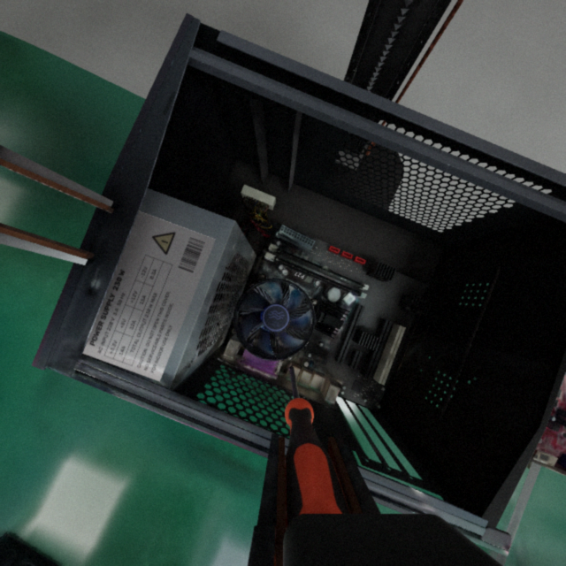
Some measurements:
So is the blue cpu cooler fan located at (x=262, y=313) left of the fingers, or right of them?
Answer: Left
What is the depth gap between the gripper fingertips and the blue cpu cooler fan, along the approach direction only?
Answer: 133 millimetres
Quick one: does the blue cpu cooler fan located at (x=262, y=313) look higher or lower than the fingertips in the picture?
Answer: Higher
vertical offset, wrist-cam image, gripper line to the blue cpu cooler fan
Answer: Up: 61 millimetres
